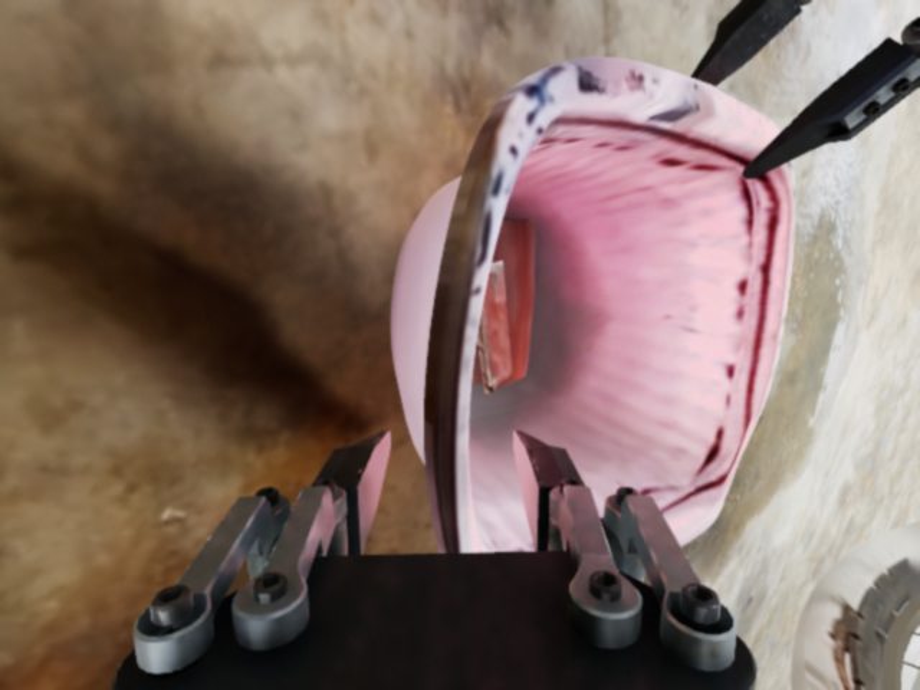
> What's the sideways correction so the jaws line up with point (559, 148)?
Right 4.6 cm
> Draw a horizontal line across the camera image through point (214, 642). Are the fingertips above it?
Yes
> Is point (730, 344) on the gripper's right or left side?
Right
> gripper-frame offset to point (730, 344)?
Right 15.0 cm, up 2.1 cm, forward 8.4 cm
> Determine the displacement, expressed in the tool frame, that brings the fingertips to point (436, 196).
Left 0.7 cm, up 9.4 cm, forward 4.5 cm
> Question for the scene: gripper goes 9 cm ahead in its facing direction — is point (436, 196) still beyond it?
No
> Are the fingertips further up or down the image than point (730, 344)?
Down
